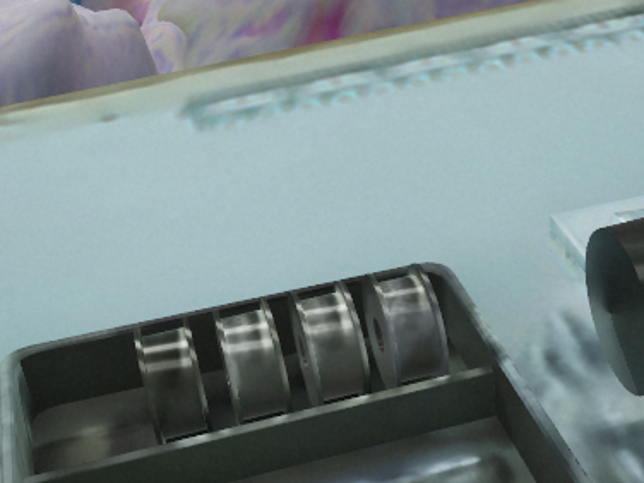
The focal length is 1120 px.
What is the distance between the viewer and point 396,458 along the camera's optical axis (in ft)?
0.580

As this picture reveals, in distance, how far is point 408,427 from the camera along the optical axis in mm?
179

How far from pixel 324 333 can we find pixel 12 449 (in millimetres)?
51

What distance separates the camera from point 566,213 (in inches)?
8.93

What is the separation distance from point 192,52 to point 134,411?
35.4 cm

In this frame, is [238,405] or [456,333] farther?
[456,333]

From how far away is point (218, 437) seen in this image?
17.1 centimetres

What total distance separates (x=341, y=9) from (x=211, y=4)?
6.6 centimetres

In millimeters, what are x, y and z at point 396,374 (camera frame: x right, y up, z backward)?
(12, -21, -178)

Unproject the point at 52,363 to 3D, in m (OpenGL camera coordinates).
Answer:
(-0.046, -0.021, -0.191)

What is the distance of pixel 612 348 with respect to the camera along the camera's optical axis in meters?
0.145

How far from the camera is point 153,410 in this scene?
0.171m

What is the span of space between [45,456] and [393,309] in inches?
2.48

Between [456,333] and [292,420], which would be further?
[456,333]

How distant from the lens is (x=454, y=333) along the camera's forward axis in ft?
0.642

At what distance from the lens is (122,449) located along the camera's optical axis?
185 millimetres
